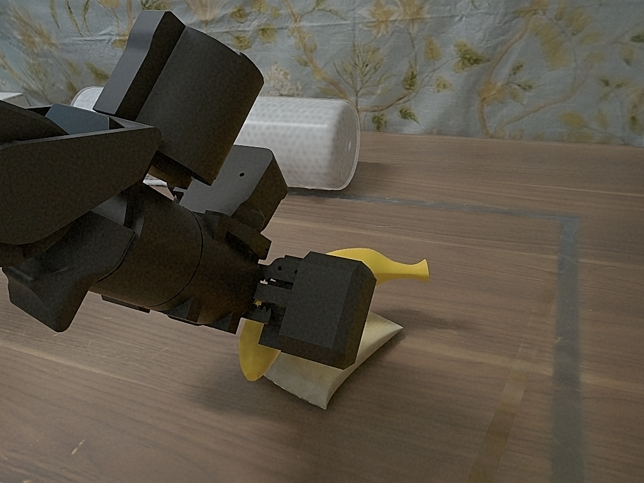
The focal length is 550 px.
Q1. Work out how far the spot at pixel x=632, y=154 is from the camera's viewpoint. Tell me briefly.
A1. Its depth is about 77 centimeters.

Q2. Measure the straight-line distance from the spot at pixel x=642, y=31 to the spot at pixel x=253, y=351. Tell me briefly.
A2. Roughly 72 centimeters.

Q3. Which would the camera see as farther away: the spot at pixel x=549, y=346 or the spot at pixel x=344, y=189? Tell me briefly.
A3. The spot at pixel x=344, y=189.

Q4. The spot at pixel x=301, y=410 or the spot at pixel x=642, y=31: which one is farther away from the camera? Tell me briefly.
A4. The spot at pixel x=642, y=31 is further away.

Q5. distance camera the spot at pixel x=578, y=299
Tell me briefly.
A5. Approximately 49 centimeters.

